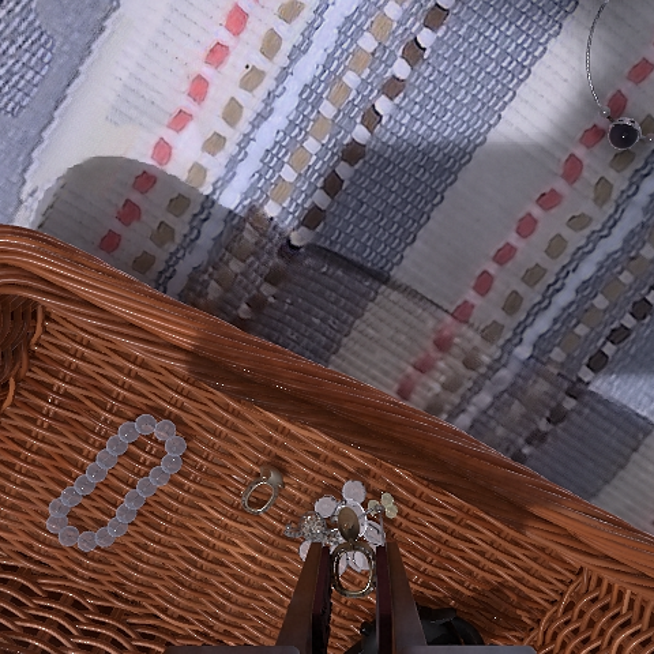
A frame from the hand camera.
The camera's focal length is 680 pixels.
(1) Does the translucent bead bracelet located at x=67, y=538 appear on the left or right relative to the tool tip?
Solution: left
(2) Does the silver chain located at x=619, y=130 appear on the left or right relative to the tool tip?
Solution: right
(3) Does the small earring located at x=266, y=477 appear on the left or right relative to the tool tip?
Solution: left
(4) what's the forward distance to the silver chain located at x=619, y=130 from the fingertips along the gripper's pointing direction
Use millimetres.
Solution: 37 mm
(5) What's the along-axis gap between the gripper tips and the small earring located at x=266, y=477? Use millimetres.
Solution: 60 mm
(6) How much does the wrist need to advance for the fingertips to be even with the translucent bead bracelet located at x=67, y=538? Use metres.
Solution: 0.068 m
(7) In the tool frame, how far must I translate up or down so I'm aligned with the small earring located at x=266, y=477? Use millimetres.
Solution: up 14 mm
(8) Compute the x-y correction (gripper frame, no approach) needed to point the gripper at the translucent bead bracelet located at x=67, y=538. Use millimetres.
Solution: left 115 mm, down 13 mm
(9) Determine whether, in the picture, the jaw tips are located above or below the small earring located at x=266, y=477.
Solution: below
